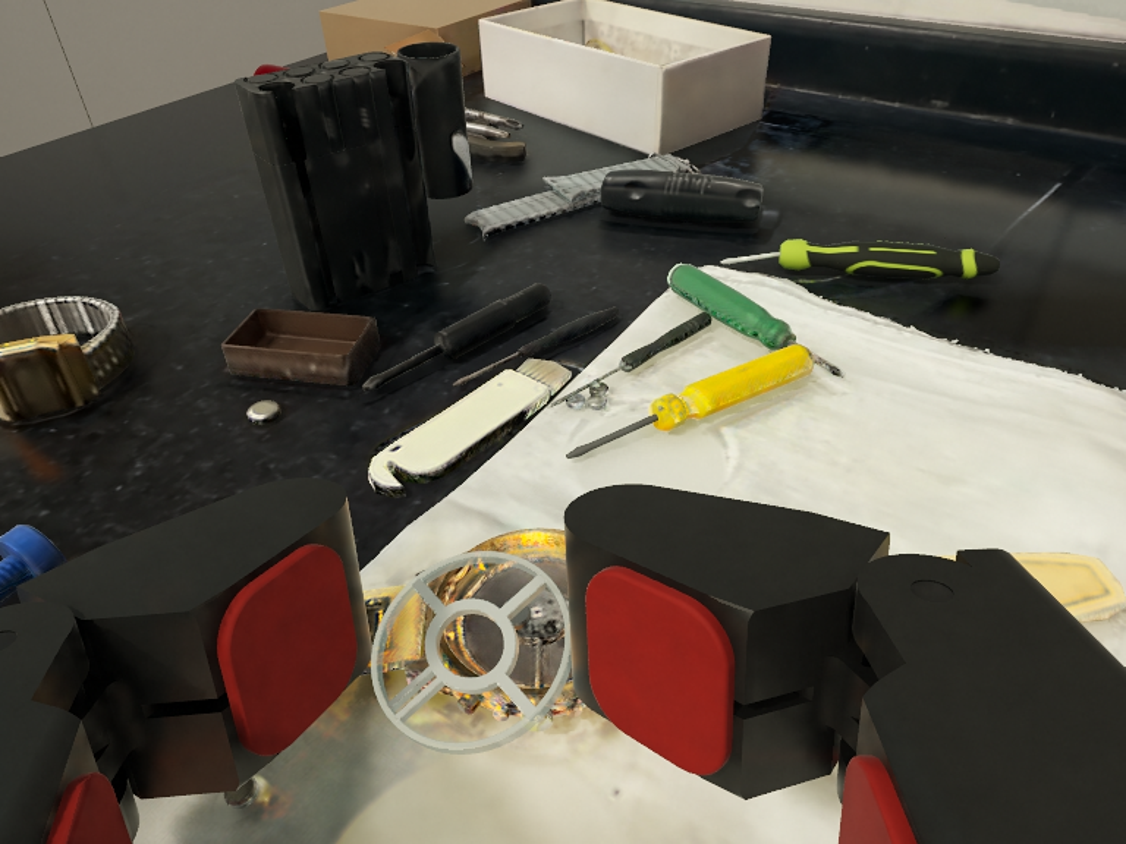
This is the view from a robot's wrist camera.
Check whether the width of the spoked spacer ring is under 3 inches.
yes
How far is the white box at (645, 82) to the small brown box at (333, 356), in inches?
10.1
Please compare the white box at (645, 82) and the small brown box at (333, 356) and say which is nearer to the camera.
small brown box
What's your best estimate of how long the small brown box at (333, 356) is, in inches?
2.2
